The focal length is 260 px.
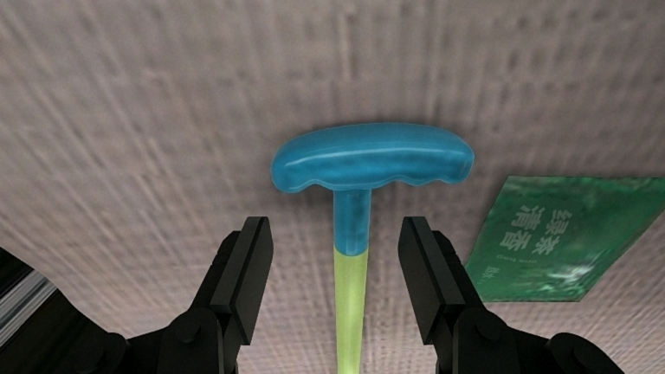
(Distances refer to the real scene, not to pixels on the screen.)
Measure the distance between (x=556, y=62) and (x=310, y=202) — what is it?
0.111 metres

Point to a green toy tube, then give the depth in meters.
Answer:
(345, 171), 0.096 meters

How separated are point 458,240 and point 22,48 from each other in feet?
0.660

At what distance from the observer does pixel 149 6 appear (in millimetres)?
83

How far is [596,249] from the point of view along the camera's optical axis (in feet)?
0.473

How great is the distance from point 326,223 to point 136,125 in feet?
0.306

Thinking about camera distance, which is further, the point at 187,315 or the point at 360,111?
the point at 360,111

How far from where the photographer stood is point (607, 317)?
7.72 inches

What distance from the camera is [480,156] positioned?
4.57 inches

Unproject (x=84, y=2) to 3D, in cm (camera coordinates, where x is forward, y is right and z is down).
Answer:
(8.2, -7.8, -5.8)

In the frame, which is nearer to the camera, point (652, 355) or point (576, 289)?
point (576, 289)

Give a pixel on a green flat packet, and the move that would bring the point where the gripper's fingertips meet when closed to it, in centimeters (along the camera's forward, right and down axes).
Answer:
(536, 223), offset (3.1, 10.2, -0.2)

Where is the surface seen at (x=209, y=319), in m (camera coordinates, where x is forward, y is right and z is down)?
(0.063, -0.030, 0.032)

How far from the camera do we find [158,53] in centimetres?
9.1

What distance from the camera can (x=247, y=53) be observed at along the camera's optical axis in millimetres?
91

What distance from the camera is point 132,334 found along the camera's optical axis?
0.201 metres

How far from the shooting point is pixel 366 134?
93 millimetres

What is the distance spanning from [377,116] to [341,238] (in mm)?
56
